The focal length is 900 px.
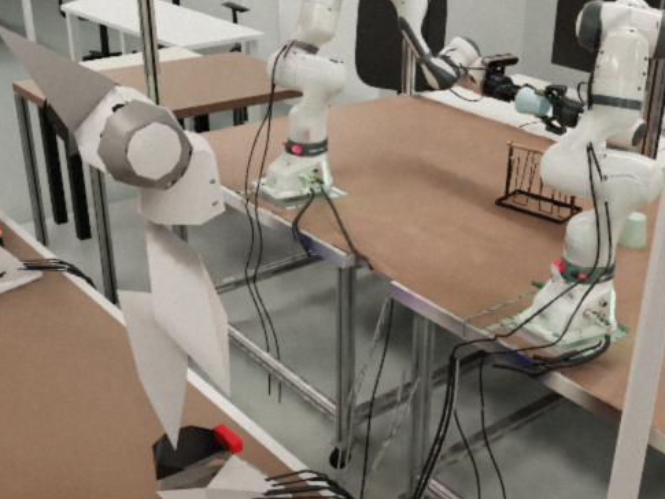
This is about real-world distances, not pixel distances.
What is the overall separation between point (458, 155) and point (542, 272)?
2.995 ft

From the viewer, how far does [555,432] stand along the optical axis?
2.852 m

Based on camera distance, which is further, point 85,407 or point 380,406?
point 380,406

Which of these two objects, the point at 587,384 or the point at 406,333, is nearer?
the point at 587,384

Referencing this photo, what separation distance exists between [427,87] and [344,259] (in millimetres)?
1978

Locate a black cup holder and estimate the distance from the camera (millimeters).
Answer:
(531, 195), 2711 millimeters

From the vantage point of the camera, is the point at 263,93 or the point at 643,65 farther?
the point at 263,93

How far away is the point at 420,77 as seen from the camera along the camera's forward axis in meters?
4.475

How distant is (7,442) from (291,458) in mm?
509

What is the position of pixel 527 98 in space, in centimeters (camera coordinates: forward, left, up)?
(250.9, -55.2, 43.0)

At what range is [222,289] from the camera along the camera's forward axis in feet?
11.284

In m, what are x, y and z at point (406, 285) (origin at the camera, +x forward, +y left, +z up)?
(2.176, -0.181, -0.089)

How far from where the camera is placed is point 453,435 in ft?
9.340

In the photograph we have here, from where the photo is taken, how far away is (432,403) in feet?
9.867

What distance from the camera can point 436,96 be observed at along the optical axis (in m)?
3.812

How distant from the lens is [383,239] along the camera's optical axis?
2427mm

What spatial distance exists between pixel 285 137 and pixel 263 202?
62.8cm

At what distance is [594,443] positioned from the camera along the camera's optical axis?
279.7 centimetres
